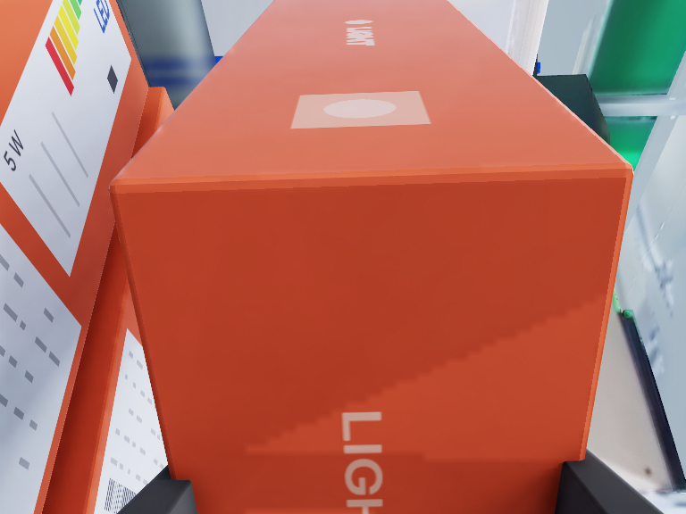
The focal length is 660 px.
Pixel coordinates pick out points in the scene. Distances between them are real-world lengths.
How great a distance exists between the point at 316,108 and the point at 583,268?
4.3 centimetres

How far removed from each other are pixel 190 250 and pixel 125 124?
0.189 meters

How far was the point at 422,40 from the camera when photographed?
141mm

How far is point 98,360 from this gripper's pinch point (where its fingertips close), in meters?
0.149

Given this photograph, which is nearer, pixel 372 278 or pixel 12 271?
pixel 372 278

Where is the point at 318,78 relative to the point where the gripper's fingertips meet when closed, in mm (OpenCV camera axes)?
(-9, -63, 1)

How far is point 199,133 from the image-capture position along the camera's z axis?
0.086m

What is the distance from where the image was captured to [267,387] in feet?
0.273

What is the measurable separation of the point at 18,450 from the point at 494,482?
0.424 ft

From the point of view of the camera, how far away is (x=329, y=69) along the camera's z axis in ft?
0.389

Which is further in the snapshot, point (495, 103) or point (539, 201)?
point (495, 103)

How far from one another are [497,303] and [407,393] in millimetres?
17

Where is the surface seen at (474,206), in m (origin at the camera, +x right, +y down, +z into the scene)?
(0.014, -0.005, 0.072)

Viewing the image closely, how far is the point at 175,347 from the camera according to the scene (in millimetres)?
81

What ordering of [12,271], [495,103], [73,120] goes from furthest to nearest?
[73,120]
[12,271]
[495,103]

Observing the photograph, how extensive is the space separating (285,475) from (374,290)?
0.103 feet

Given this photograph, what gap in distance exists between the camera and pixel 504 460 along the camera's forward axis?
8.8 cm

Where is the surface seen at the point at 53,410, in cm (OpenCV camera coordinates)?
(-8.1, 4.3, 18.5)

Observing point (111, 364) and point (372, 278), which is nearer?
point (372, 278)

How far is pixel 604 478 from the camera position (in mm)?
83

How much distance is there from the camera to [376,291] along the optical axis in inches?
3.01

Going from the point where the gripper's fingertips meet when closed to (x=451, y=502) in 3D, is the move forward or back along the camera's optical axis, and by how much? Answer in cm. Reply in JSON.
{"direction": "back", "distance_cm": 1.9}

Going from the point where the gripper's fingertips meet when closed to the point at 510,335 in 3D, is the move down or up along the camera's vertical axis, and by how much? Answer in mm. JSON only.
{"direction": "up", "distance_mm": 23}

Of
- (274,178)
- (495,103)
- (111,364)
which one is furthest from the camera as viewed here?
(111,364)

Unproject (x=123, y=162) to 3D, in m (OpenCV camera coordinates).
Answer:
(-0.080, -0.035, 0.243)

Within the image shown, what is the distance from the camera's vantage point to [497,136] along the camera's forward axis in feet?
0.263

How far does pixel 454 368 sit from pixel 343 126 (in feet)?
0.111
